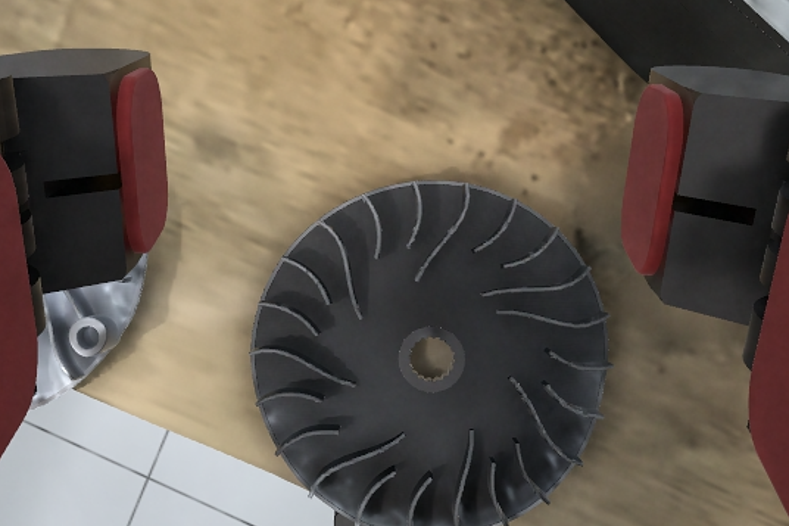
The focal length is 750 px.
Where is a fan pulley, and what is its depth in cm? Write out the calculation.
Pixel: (389, 429)
Edges: (253, 324), (601, 396)
Size in the image = sqrt((601 - 253)**2 + (396 - 324)**2) = 355 px
Real size ~ 12.3 cm
Depth = focal length * real size / size in the image = 750 * 12.3 / 355 = 26.0 cm
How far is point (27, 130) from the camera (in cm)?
12.4
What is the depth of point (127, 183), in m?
0.14
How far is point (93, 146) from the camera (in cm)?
13.0
